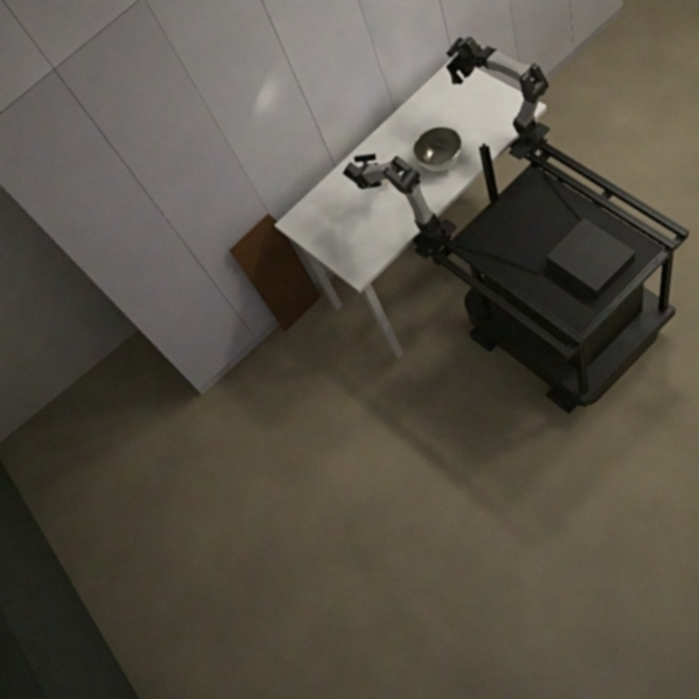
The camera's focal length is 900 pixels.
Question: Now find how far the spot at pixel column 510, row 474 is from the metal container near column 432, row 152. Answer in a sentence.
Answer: I get 1.49 metres.

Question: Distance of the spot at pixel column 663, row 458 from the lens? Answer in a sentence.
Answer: It's about 3.90 metres away.

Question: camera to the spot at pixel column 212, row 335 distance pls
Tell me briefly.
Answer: 4.43 metres, roughly.

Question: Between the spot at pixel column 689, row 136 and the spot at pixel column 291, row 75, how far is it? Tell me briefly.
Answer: About 2.17 metres, straight-line.

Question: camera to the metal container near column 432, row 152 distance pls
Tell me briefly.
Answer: About 4.06 metres from the camera.

